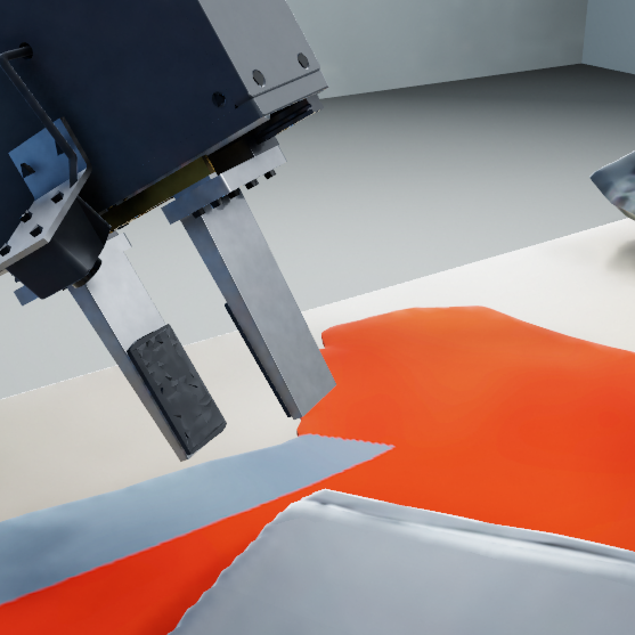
[INFO] pixel (605,634) vs pixel (499,470) nearer: Pixel (605,634)
[INFO] pixel (276,350) depth: 0.359 m
[INFO] pixel (517,485) distance from viewpoint: 0.451 m
[INFO] pixel (328,424) z-depth: 0.498 m
[INFO] more distant of pixel (498,515) / pixel (303,547): Pixel (498,515)
